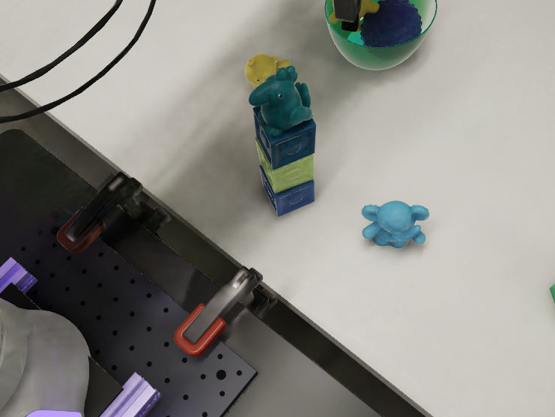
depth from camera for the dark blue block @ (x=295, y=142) 63.7 centimeters
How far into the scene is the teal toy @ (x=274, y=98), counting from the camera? 58.2 centimeters
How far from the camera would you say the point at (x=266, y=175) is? 72.7 centimeters
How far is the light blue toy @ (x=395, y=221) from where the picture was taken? 65.4 centimeters
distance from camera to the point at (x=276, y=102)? 58.6 centimeters
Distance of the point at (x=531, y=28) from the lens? 86.9 centimeters
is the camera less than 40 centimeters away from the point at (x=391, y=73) No
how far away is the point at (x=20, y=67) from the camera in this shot 91.2 centimeters
